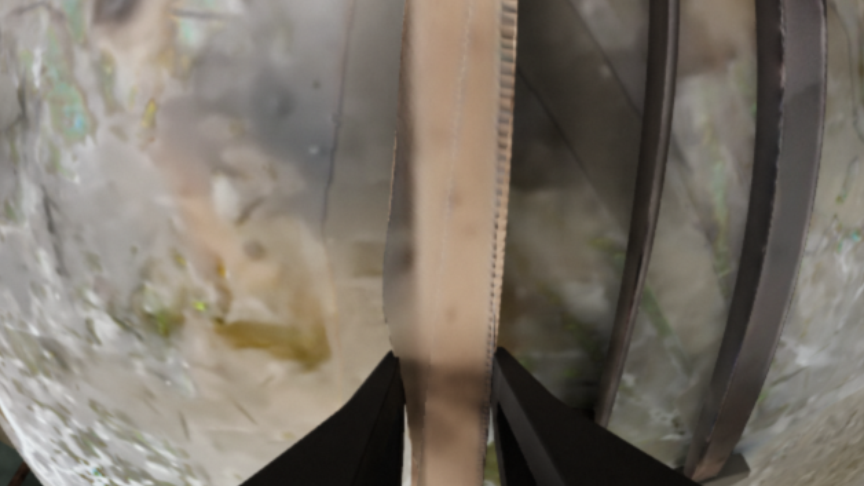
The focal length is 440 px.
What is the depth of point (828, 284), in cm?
17.8
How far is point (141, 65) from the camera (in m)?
0.128
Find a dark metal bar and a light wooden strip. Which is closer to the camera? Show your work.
Dark metal bar: pixel (800, 139), depth ~ 12.7 cm
Light wooden strip: pixel (460, 304), depth ~ 9.9 cm
Depths: 9.9 < 12.7
Answer: light wooden strip
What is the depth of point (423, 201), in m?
0.087
